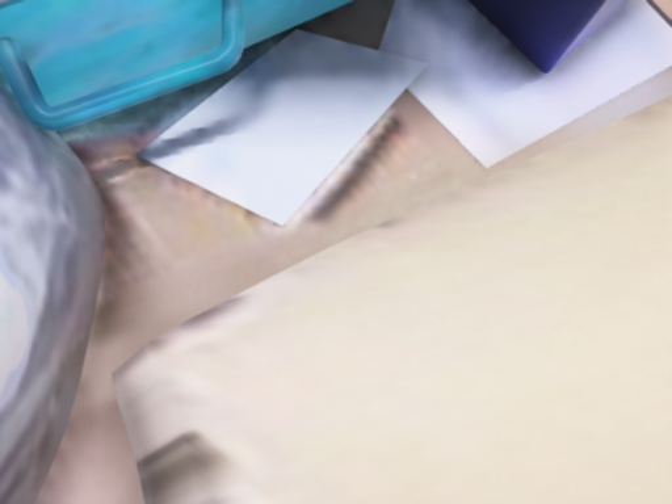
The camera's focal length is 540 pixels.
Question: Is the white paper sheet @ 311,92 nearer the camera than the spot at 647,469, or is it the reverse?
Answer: spot at 647,469

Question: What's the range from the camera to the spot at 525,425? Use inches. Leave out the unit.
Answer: 7.0

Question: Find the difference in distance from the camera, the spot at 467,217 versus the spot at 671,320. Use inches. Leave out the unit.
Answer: 1.2

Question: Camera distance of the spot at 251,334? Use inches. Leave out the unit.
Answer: 7.6

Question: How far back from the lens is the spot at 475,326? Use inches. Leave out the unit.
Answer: 7.6

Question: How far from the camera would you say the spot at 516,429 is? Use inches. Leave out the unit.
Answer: 7.0

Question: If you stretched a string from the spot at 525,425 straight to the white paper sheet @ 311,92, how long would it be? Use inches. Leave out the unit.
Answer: 8.0

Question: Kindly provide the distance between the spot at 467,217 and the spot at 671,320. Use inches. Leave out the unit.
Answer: 3.2

